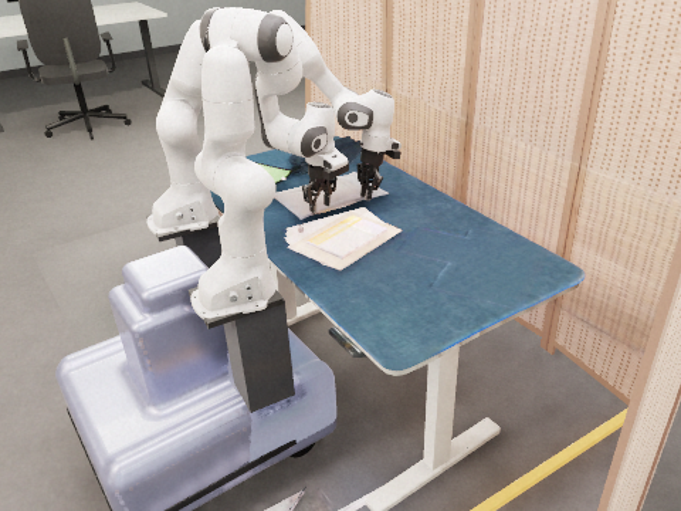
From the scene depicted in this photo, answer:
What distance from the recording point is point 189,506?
70.11 inches

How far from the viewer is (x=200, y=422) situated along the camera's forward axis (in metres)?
1.728

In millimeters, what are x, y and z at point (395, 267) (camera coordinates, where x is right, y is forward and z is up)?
(158, 1725, -35)

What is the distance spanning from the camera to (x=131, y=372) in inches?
75.32

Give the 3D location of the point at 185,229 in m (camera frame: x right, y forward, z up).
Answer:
(-0.489, 1.931, 0.083)

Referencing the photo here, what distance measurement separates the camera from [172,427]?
1728 mm

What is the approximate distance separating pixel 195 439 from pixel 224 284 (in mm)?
487

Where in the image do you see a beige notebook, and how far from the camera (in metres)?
(322,256), 1.780 metres

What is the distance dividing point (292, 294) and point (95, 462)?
114.3 cm

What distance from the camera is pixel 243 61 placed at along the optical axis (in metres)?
1.311

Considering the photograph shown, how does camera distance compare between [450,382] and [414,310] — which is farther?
[450,382]

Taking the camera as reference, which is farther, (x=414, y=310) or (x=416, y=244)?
(x=416, y=244)

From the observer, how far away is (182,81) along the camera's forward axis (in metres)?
1.740

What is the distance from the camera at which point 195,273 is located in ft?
5.641

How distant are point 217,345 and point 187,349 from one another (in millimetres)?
93

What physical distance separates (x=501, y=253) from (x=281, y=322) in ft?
2.223

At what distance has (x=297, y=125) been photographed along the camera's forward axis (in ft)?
5.499
